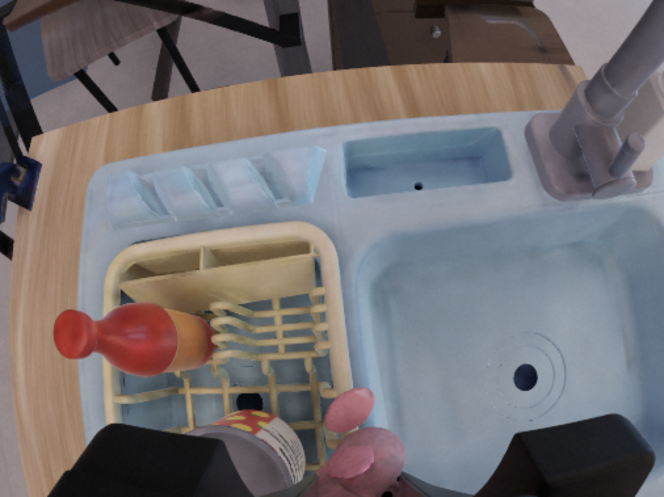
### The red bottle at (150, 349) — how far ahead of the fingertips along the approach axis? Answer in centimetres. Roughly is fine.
2 cm

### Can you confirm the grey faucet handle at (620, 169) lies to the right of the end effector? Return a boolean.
true

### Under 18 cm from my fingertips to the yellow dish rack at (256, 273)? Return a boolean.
true

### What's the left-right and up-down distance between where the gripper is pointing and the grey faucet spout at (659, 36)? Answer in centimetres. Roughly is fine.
12 cm to the right, then 18 cm up

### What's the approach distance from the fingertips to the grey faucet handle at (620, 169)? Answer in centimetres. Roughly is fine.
4 cm

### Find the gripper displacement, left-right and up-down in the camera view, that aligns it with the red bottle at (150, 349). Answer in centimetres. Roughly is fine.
8 cm to the left, then 5 cm up

